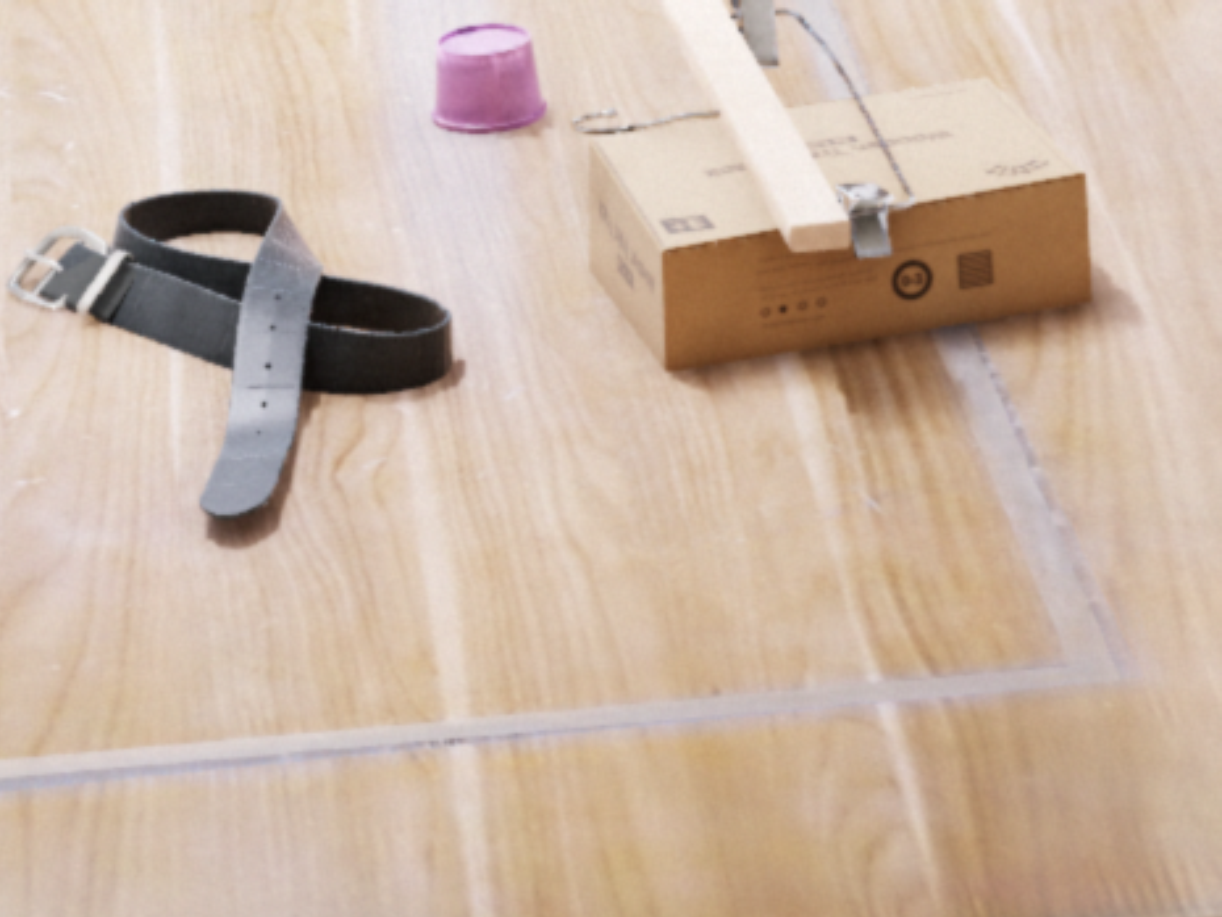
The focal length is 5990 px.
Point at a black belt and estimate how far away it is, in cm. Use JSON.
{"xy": [253, 303], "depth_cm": 280.2}
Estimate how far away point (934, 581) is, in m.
2.537
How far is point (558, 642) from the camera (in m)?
2.519
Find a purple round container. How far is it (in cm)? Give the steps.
Location: (482, 59)
Edges: (436, 78), (538, 78)
Apparent size = 538 - 436 = 102 px
Real size ≈ 5.2 cm
Distance from the camera = focal length · real size / apparent size = 5990 · 5.2 / 102 = 305.4 cm
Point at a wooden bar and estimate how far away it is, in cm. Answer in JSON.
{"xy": [800, 211], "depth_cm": 270.8}
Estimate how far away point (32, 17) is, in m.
3.326
